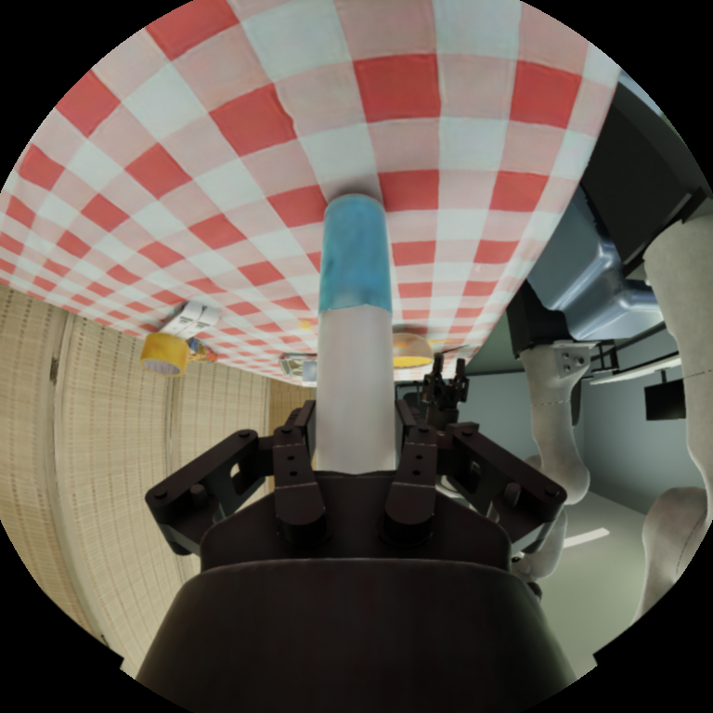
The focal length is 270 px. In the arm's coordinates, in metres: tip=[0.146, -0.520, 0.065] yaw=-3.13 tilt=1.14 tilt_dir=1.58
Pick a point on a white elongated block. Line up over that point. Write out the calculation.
White elongated block: at (187, 327)
Spot straight below the gripper: (353, 212)
Offset right in the picture ≈ -0.267 m
Offset up in the picture ≈ -0.194 m
Picture right, in the arm's axes = (cos(yaw), sin(yaw)) = (cos(-3.13), sin(-3.13)) = (-1.000, -0.012)
Picture up, in the arm's axes = (-sin(yaw), cos(yaw)) = (0.012, -1.000)
Move = offset right × picture right + offset up × picture up = -0.267 × (-1.000, -0.012) + (-0.194) × (0.012, -1.000) = (0.265, 0.197) m
Target = tip + move = (0.146, -0.520) + (0.265, 0.197) = (0.411, -0.323) m
Distance to move = √(0.265² + 0.197²) = 0.330 m
Lined up to begin with (within 0.02 m)? 0.330 ≥ 0.02, so no
